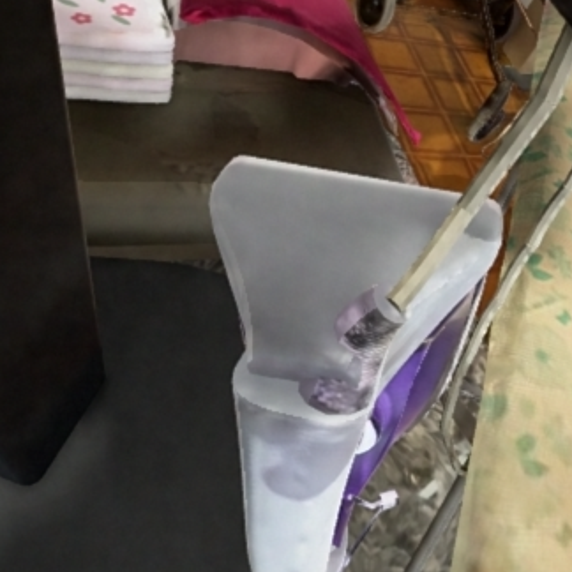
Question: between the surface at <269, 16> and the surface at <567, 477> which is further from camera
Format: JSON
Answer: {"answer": "surface at <269, 16>"}

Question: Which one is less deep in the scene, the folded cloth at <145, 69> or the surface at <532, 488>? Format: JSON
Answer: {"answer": "surface at <532, 488>"}

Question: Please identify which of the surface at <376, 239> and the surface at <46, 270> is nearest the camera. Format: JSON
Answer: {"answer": "surface at <376, 239>"}

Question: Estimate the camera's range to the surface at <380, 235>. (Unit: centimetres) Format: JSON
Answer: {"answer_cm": 15.8}

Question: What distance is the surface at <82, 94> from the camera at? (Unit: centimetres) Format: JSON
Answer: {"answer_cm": 82.6}

